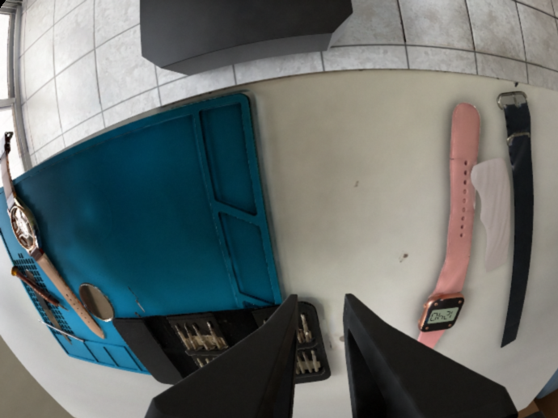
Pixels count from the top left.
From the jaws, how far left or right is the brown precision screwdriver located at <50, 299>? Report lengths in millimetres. left: 297
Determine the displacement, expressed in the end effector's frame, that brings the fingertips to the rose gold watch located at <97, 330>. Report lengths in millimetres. left: 237, then down: 111, then forward: 61
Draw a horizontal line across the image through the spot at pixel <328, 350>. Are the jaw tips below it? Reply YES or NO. NO
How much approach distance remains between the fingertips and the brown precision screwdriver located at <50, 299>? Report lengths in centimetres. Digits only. 5.5
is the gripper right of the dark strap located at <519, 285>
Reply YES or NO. NO
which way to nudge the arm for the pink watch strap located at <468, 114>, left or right right
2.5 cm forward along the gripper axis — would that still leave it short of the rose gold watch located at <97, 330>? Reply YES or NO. YES
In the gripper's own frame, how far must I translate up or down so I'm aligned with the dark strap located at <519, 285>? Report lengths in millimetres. down: 52
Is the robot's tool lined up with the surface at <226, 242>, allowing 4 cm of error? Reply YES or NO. NO
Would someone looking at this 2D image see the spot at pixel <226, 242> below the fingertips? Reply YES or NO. NO
